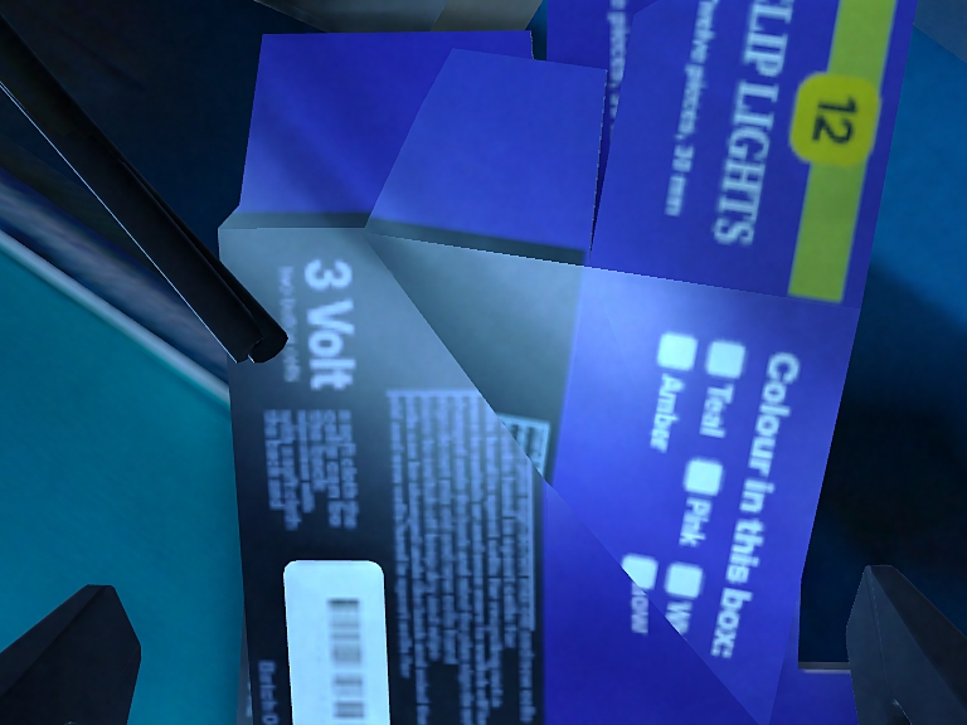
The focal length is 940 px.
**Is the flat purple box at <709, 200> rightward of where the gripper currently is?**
Yes.

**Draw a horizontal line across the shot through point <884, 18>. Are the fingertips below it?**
Yes.

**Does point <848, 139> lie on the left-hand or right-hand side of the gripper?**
Right.

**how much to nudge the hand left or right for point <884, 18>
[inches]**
Right 1.9 in.

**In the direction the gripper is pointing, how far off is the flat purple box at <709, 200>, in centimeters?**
Roughly 3.2 cm.

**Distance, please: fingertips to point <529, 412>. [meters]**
Roughly 0.025 m.

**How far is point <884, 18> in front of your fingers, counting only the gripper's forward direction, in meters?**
Roughly 0.043 m.

